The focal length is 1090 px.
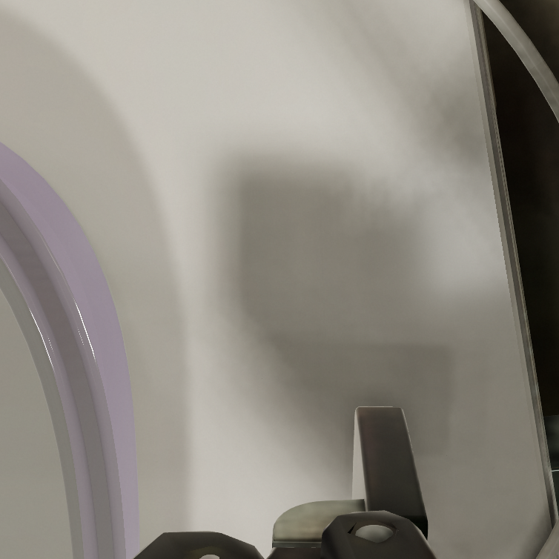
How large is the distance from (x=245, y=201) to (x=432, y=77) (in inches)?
1.57

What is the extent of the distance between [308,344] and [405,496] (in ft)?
0.227

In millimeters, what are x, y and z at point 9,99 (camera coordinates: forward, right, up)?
(202, -50, 33)

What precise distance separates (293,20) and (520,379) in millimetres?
75

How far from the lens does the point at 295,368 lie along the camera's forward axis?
0.671 feet

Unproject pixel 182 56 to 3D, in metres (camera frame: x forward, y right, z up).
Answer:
(0.193, -0.017, 0.039)

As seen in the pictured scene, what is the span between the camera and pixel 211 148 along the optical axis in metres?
0.197

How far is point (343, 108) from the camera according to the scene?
19.0 cm

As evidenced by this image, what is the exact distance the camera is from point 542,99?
1066mm

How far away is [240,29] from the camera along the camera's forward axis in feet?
0.624

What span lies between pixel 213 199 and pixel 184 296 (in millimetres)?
20

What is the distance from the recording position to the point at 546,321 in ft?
3.680

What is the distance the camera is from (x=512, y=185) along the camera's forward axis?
109.3 centimetres

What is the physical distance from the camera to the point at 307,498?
0.211 meters

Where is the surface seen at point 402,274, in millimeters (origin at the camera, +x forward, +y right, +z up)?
(196, 22, 1)

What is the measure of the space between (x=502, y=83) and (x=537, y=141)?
0.220ft

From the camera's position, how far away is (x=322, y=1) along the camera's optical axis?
186 millimetres

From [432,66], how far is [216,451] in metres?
0.084
